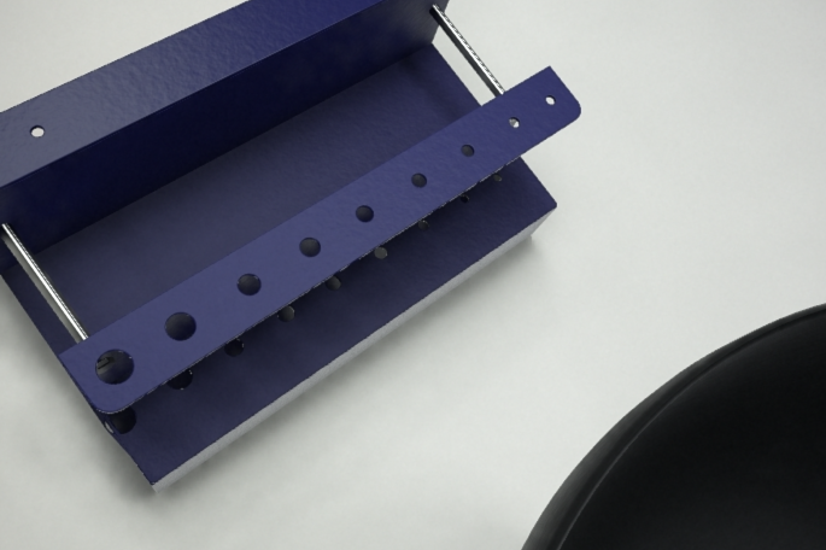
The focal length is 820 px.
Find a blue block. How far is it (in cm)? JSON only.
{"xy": [359, 121], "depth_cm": 32.2}
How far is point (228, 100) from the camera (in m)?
0.27
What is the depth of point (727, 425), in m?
0.20
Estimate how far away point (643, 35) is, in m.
0.42
